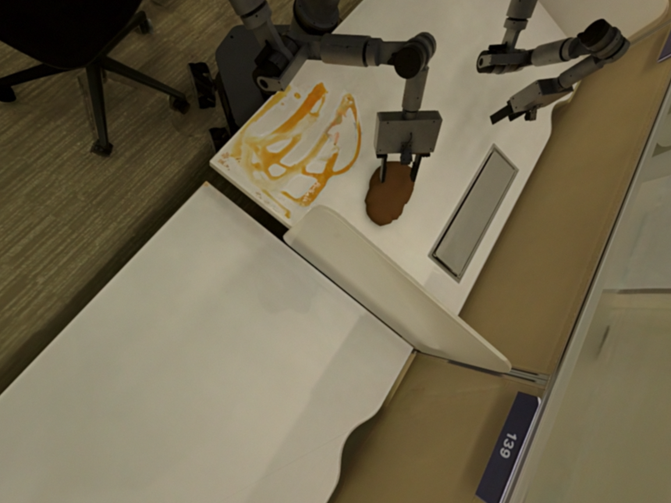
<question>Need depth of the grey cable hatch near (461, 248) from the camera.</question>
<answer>39.3 inches</answer>
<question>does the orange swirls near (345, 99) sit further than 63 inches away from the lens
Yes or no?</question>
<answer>no</answer>
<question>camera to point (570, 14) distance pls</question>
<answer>51.1 inches</answer>
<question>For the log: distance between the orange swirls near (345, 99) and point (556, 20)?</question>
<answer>42.9 inches</answer>
